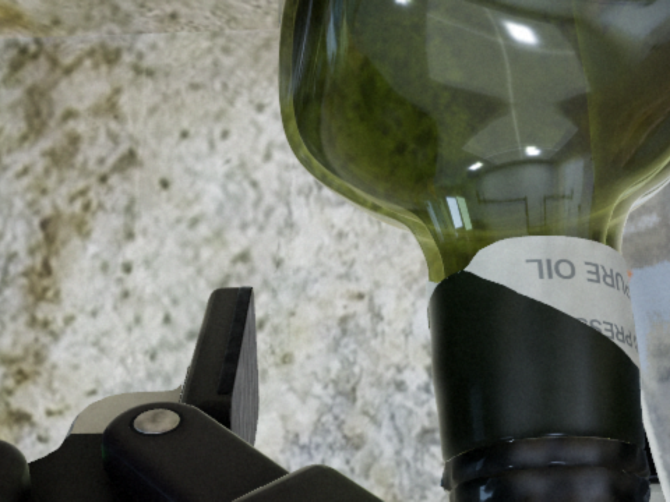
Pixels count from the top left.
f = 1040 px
<question>What distance separates the spot at pixel (x=27, y=57) from the spot at pixel (x=103, y=20), in centimeters? Roughly is fine.</question>
<answer>4 cm</answer>
<question>Of the spot at pixel (x=103, y=20) and the spot at pixel (x=56, y=470), which sits deeper in the scene?</question>
<answer>The spot at pixel (x=103, y=20)</answer>
<question>Determine the distance from the spot at pixel (x=159, y=202) to the spot at pixel (x=56, y=470). Measure in centimeters. Roughly is fine.</question>
<answer>38 cm</answer>
<question>Does the spot at pixel (x=98, y=208) lie farther from the camera than the spot at pixel (x=212, y=423)? Answer yes or no.</question>
<answer>Yes</answer>
<question>dist the spot at pixel (x=98, y=208) to the spot at pixel (x=212, y=423), in centimeters? Roughly is fine.</question>
<answer>39 cm</answer>
<question>What depth does the camera see the spot at pixel (x=159, y=202) at, in centimeters? Roughly is fine.</question>
<answer>49 cm</answer>
<question>The spot at pixel (x=27, y=57) and the spot at pixel (x=172, y=392): which of them is farther from the lens?</question>
<answer>The spot at pixel (x=27, y=57)</answer>
